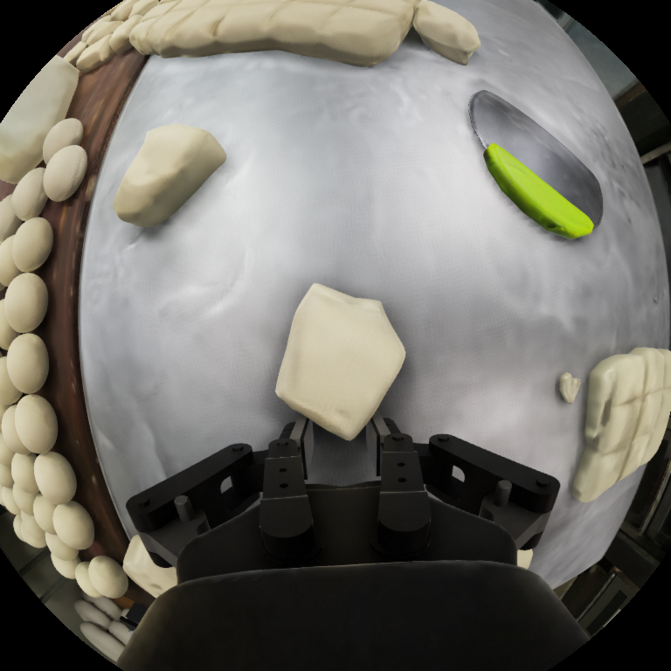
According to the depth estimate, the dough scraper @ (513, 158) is 13.9 cm from the camera.
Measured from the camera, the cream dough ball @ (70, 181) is 13.8 cm away.
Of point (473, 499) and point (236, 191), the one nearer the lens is point (473, 499).
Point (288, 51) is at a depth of 14.4 cm.
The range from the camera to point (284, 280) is 15.7 cm.
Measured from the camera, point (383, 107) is 15.1 cm away.
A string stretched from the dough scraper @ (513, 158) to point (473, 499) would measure 21.2 cm.
